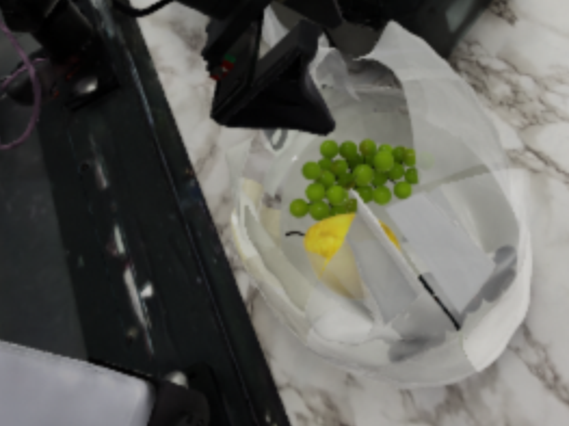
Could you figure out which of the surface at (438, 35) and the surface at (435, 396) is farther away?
the surface at (438, 35)
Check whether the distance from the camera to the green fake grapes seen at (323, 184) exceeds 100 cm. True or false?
false
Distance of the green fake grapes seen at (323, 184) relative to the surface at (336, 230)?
6.6 cm
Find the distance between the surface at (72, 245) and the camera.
84.5 cm
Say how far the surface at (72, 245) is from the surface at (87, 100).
20.8 cm
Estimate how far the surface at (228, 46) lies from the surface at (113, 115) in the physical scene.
49.0 cm
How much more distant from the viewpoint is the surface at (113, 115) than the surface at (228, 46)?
46.2 cm
